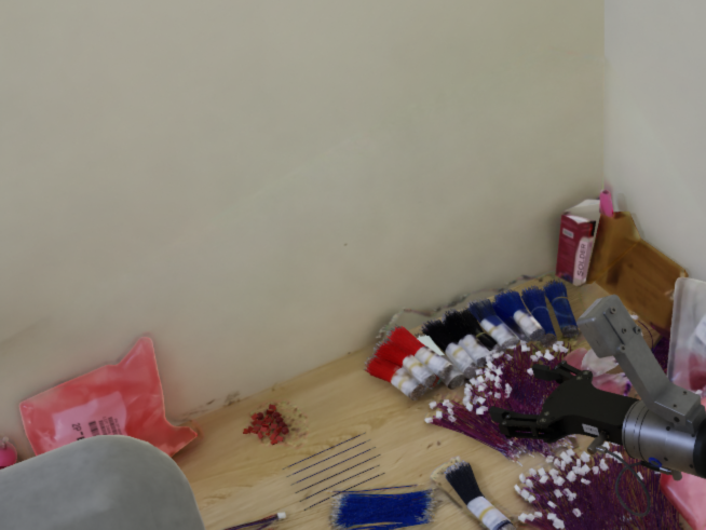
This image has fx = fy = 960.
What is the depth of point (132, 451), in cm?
40.8
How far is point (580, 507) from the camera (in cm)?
115.0
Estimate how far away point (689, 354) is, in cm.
132.0
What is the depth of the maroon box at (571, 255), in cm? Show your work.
Physical span ≈ 10.9 cm
Edges: (567, 281), (579, 217)
Span in pixels = √((579 − 567)² + (281 − 217)²) = 65 px
Depth = focal length × physical span ÷ span in pixels = 960 × 10.9 ÷ 65 = 161.0 cm
